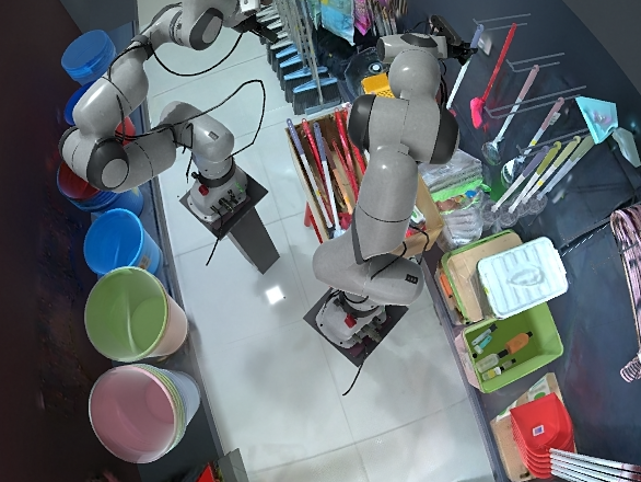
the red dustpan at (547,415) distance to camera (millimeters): 1524
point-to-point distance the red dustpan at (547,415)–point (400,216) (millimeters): 1460
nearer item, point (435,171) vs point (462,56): point (462,56)
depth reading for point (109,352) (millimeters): 1485
